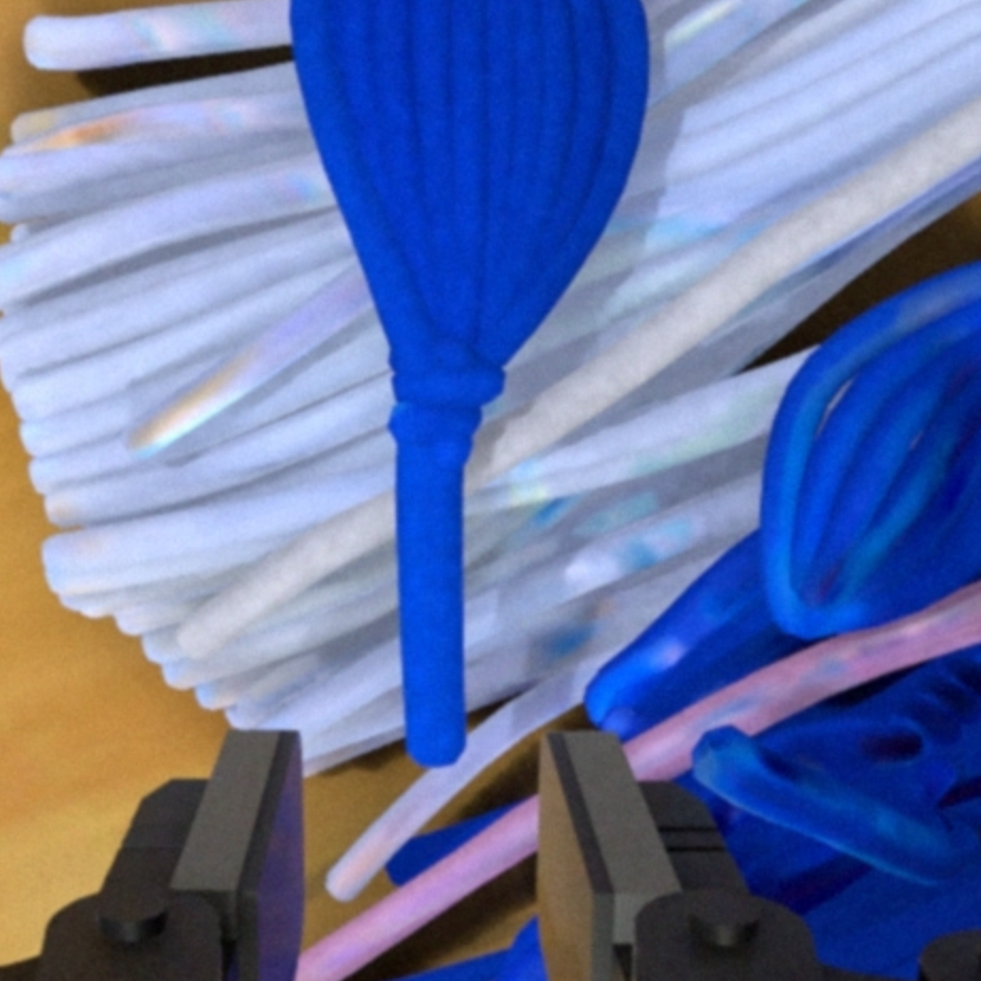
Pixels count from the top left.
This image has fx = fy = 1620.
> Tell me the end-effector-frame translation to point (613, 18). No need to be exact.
2 cm to the right; 8 cm up; 6 cm forward.
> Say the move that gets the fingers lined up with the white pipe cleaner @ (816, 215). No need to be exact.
5 cm to the right; 6 cm up.
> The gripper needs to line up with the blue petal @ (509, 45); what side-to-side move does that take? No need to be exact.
1 cm to the right.
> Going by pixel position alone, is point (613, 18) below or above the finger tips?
Above.
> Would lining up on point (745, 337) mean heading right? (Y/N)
Y.
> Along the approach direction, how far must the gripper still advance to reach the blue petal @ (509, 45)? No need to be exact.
5 cm.
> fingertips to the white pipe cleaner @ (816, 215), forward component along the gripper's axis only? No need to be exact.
5 cm.
